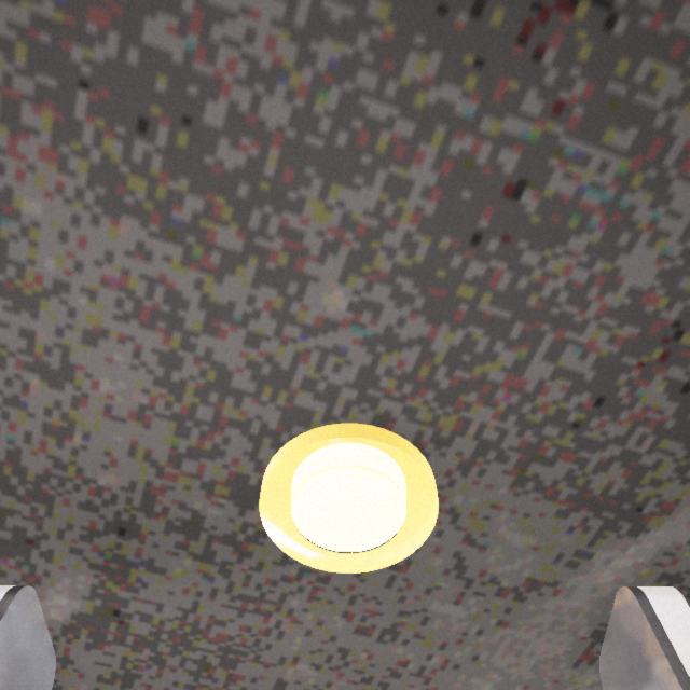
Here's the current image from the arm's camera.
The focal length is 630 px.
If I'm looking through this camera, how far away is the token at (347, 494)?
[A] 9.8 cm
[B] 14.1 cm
A
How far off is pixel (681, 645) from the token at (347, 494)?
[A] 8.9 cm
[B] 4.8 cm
B
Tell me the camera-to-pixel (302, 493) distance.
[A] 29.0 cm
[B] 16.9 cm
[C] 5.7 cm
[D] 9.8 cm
D
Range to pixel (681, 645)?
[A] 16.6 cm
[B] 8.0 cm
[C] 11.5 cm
B
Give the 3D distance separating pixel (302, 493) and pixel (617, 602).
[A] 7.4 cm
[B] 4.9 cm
B
